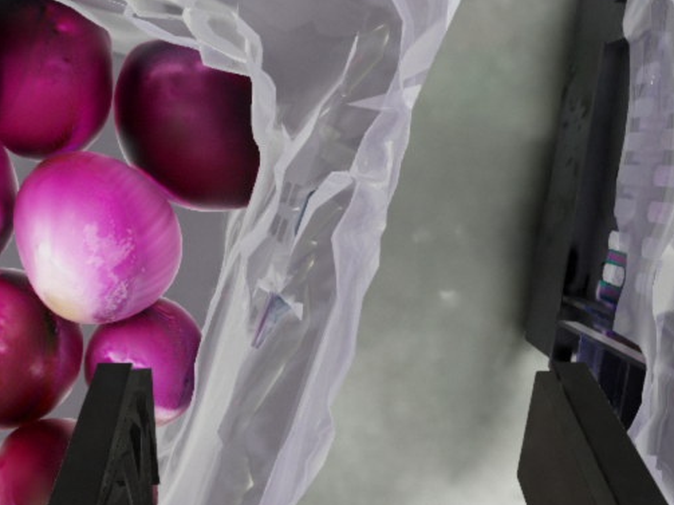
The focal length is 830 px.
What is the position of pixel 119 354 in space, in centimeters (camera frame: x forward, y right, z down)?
(39.7, -10.5, 5.0)

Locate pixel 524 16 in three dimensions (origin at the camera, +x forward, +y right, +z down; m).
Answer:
(0.467, 0.104, -0.132)

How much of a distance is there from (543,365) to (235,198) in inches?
8.61

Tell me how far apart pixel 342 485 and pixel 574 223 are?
203 millimetres

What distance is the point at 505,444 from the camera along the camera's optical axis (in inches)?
19.55

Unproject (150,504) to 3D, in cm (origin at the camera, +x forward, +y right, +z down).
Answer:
(15.6, -3.5, 4.8)

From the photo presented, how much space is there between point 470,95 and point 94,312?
9.48 inches

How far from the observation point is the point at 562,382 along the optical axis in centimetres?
15.3

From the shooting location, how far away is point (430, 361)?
19.08 inches

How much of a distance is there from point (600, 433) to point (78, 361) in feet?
1.024

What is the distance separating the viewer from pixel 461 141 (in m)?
0.471

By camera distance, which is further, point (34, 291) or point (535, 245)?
point (535, 245)

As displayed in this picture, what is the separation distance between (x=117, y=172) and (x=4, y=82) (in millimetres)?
63

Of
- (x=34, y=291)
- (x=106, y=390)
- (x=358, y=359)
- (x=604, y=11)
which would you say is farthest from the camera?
(x=358, y=359)

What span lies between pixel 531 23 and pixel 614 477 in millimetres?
379

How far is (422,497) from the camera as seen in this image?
494 mm

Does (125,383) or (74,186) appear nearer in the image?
(125,383)

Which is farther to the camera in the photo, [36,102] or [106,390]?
[36,102]

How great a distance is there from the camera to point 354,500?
0.489 metres

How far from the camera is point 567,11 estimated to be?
0.470m

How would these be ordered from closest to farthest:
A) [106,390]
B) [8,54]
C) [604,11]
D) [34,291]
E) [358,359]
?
1. [106,390]
2. [8,54]
3. [34,291]
4. [604,11]
5. [358,359]

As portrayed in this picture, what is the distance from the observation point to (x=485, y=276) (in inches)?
19.00

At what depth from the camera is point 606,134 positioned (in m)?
0.405
